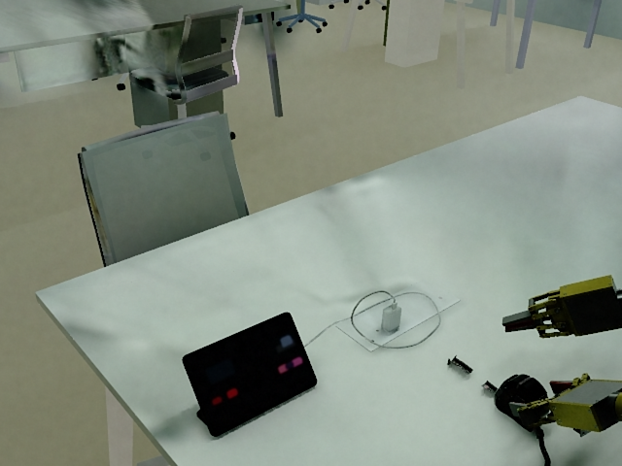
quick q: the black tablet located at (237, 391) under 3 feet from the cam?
No.
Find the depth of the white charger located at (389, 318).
About 4.5 feet.
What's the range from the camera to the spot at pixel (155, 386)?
About 4.0 feet.
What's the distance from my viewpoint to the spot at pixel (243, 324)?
About 4.6 feet.
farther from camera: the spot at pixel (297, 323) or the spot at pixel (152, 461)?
The spot at pixel (152, 461).
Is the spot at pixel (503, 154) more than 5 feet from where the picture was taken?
Yes.
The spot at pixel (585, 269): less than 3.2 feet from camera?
No.
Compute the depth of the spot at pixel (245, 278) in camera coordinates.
About 5.1 feet.
